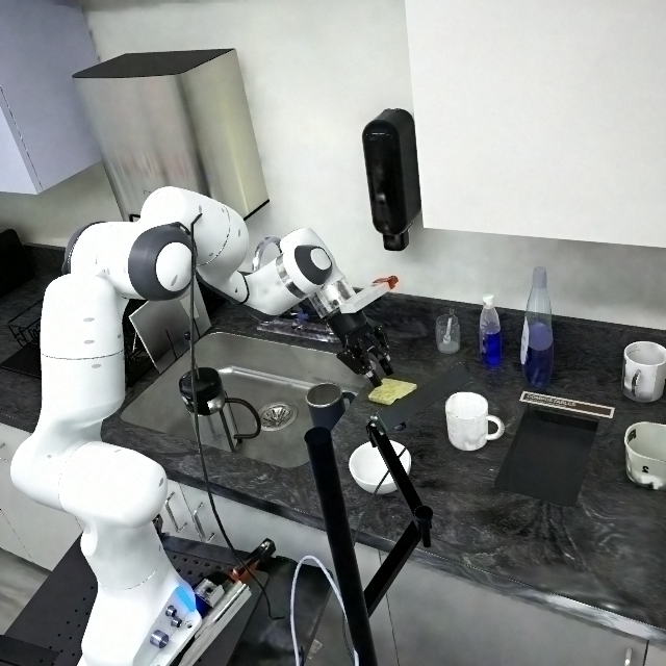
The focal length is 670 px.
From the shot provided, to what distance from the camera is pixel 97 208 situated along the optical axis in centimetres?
202.6

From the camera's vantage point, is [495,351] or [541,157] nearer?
[541,157]

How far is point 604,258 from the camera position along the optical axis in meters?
1.36

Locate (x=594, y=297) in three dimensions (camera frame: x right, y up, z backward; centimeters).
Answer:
(55.1, 7.6, -141.5)

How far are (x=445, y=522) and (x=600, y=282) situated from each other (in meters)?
0.60

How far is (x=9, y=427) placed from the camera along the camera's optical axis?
170.4 centimetres

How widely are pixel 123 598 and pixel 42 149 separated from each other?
105.9 centimetres

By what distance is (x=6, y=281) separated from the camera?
7.191ft

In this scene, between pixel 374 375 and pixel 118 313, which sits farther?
pixel 374 375

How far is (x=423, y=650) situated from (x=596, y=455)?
0.53 metres

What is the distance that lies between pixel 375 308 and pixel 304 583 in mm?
714

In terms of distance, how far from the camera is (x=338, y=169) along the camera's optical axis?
1.54m

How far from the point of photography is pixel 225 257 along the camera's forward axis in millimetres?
1079

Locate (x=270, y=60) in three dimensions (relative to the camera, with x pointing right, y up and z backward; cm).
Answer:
(-13.7, 59.4, -146.6)

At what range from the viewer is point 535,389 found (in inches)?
56.82

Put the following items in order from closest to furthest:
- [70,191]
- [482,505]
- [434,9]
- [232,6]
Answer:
1. [434,9]
2. [482,505]
3. [232,6]
4. [70,191]

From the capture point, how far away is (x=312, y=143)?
5.027ft
